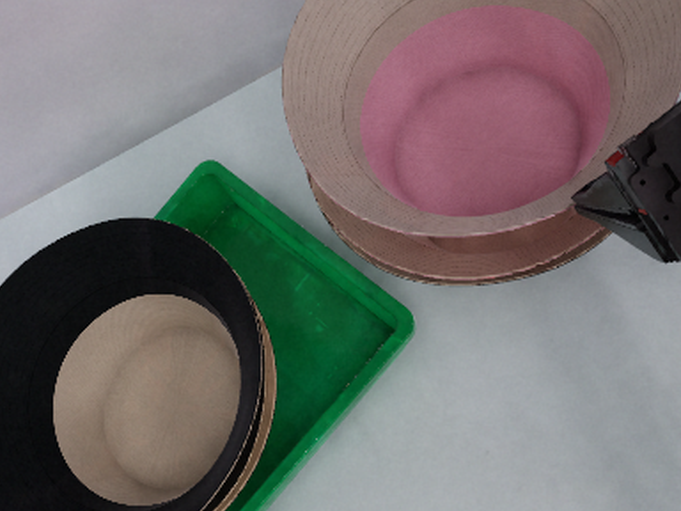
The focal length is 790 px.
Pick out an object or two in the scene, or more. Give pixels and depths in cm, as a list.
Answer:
- pink beige hat [499, 50]: 62.9 cm
- black beige hat [101, 405]: 67.0 cm

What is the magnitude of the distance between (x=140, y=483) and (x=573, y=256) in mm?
382

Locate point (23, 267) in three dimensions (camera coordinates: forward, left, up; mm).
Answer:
(597, 245, -8)

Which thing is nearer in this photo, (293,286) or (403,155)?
(403,155)

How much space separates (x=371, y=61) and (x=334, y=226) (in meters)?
0.124

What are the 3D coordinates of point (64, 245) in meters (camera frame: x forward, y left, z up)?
(0.598, 0.212, 0.008)

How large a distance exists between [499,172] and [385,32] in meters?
0.132

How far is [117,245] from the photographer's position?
0.599 meters

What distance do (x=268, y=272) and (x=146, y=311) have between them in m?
0.122

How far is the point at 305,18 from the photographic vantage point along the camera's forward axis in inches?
21.99

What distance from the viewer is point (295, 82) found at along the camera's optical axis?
546mm

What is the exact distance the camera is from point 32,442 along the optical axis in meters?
0.591

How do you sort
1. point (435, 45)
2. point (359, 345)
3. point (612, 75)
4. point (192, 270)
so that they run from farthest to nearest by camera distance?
point (359, 345), point (435, 45), point (192, 270), point (612, 75)

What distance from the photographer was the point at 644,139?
36.6cm

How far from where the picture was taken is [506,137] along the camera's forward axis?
2.038 feet

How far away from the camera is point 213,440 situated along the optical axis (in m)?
0.638

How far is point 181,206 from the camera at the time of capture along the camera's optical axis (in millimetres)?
706

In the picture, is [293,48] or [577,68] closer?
[293,48]
